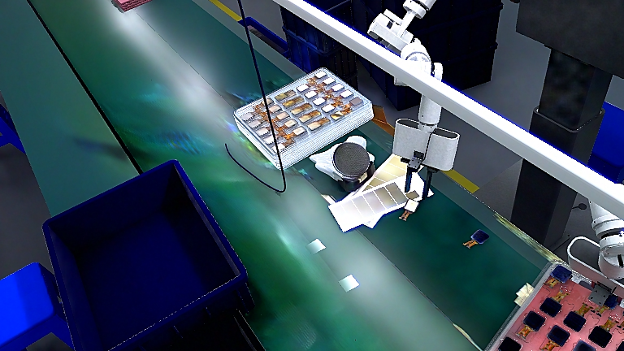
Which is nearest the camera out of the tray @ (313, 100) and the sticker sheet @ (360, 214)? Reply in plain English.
Looks like the sticker sheet.
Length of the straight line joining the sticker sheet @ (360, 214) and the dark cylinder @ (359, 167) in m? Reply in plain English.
I'd say 0.14 metres.
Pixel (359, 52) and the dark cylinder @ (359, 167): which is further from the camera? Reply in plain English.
The dark cylinder @ (359, 167) is the more distant one.
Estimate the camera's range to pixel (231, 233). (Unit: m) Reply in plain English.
Depth: 1.46 metres.
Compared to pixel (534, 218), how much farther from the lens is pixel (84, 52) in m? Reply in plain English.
Close to 0.63 metres.
